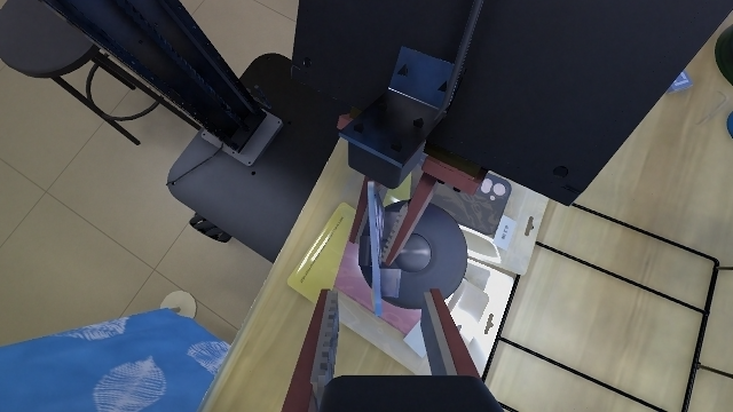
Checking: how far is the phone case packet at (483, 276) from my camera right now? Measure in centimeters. 34.4cm
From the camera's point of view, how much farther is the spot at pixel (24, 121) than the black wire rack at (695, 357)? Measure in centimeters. 93.9cm
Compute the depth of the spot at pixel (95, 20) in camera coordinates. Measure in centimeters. 42.1cm
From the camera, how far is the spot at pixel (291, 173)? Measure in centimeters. 84.3cm
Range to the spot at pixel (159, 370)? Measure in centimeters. 66.2cm
